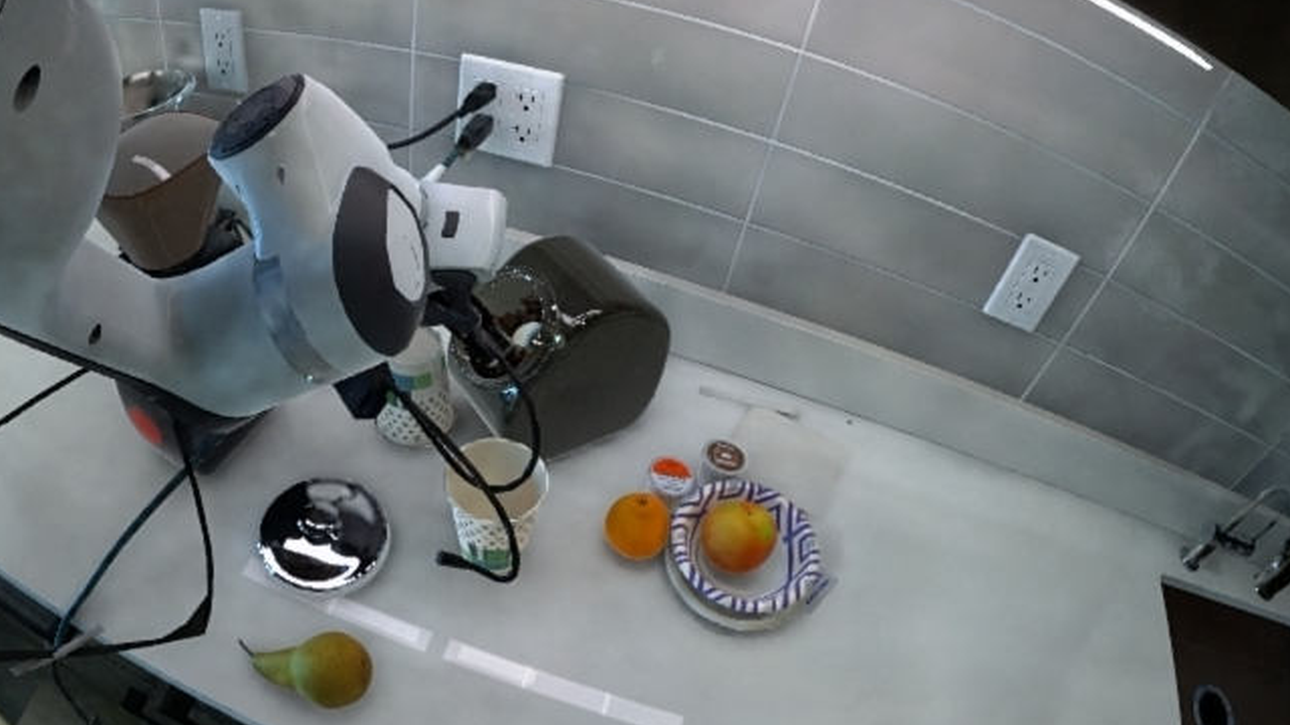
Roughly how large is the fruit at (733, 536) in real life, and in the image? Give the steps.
Physical span ≈ 7.7 cm
Edge pixels: (699, 536), (778, 536)
Span in pixels = 778 - 699 = 79 px
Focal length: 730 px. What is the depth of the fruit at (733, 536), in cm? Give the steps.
Depth = focal length · physical span / span in pixels = 730 · 7.7 / 79 = 71.2 cm
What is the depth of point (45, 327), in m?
0.25
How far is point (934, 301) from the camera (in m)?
0.77
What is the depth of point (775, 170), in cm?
71.3
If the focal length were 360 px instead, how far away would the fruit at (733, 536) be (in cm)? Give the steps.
Depth = focal length · physical span / span in pixels = 360 · 7.7 / 79 = 35.1 cm
